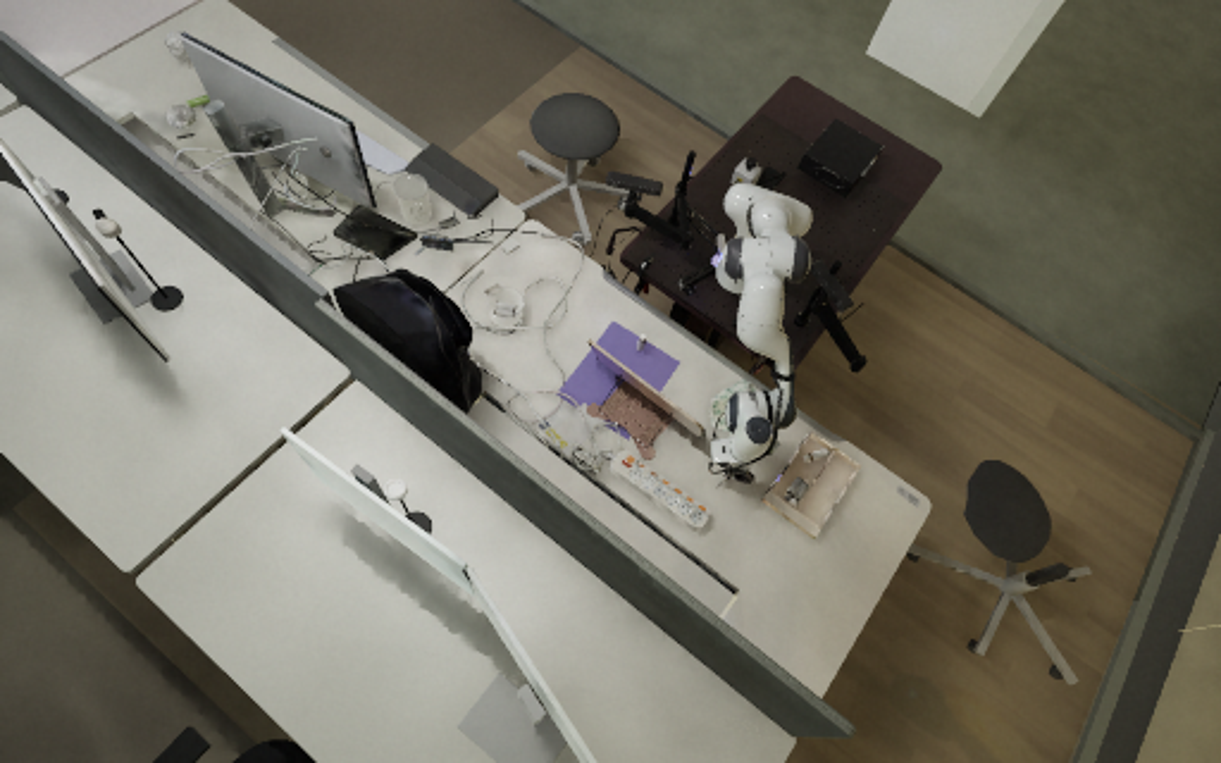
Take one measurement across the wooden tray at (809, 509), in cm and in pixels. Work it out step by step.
Actual span ≈ 18.8 cm
Edge pixels: (784, 465), (838, 502)
Span in the image = √((838 - 784)² + (502 - 465)²) = 65 px
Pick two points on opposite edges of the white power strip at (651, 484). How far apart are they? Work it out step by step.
Actual span ≈ 33.9 cm
Edge pixels: (608, 454), (705, 523)
Span in the image = √((705 - 608)² + (523 - 454)²) = 119 px
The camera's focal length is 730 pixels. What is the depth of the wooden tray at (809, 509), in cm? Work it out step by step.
Depth = focal length × actual span / span in the image = 730 × 18.8 / 65 = 211.1 cm
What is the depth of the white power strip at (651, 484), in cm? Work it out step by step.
Depth = focal length × actual span / span in the image = 730 × 33.9 / 119 = 208.0 cm
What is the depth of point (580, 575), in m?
2.004
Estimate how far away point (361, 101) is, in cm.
267.9
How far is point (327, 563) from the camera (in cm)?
195.0
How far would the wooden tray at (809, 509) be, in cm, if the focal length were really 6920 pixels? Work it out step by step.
Depth = focal length × actual span / span in the image = 6920 × 18.8 / 65 = 2001.5 cm
